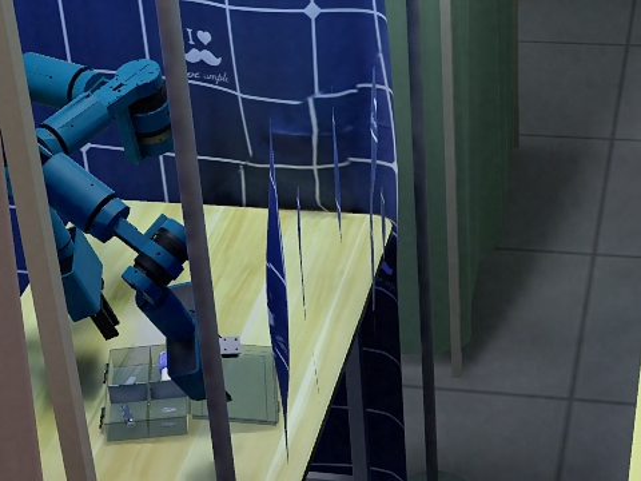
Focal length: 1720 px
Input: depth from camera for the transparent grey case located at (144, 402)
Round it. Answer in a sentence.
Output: The transparent grey case located at (144, 402) is at a depth of 2.7 m.
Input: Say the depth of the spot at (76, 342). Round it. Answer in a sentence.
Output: The picture puts the spot at (76, 342) at a depth of 2.9 m.
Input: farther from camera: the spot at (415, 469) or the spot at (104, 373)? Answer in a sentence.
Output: As for the spot at (415, 469) and the spot at (104, 373), the farther away is the spot at (415, 469).
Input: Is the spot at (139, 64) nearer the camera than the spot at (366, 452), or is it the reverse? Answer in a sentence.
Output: Of the spot at (139, 64) and the spot at (366, 452), the shallower in depth is the spot at (139, 64).
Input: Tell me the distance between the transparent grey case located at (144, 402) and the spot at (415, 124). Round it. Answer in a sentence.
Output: The transparent grey case located at (144, 402) and the spot at (415, 124) are 0.8 m apart.
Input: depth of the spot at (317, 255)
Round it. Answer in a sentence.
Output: In this image, the depth of the spot at (317, 255) is roughly 3.0 m.
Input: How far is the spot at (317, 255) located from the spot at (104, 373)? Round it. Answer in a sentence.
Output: The real-world distance between the spot at (317, 255) and the spot at (104, 373) is approximately 0.5 m.
